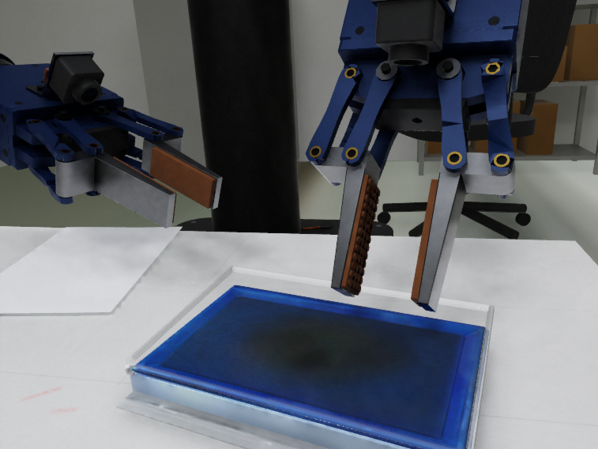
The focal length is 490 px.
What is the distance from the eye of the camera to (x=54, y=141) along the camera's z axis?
27.9 centimetres

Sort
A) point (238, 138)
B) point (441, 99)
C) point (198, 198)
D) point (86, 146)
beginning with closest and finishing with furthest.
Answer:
point (441, 99) < point (86, 146) < point (198, 198) < point (238, 138)

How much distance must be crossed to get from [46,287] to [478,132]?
162.4 centimetres

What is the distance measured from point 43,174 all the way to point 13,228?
0.607ft

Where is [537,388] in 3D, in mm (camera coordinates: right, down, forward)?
(101, 69, 206)

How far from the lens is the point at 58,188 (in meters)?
0.279

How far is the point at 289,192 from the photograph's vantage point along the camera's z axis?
824mm

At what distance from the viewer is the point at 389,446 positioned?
0.157m

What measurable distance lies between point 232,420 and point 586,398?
143mm

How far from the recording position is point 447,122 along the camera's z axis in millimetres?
210

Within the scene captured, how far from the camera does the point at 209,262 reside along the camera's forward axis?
35.1cm

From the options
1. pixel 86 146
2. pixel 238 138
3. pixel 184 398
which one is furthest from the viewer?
pixel 238 138

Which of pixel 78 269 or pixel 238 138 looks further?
pixel 238 138

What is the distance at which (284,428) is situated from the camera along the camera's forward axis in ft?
0.572

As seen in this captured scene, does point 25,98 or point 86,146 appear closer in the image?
point 86,146

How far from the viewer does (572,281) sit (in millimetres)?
297

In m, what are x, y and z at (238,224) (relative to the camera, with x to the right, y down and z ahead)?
(-0.101, -0.001, 0.811)

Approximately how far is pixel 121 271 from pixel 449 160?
236 millimetres

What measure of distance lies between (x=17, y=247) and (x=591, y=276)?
42.2 centimetres

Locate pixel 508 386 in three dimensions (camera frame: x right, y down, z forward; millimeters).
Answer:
(89, 69, 208)

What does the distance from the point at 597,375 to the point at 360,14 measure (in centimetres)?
19.8

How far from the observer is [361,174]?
224mm

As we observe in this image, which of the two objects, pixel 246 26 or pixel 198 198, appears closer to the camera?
pixel 198 198
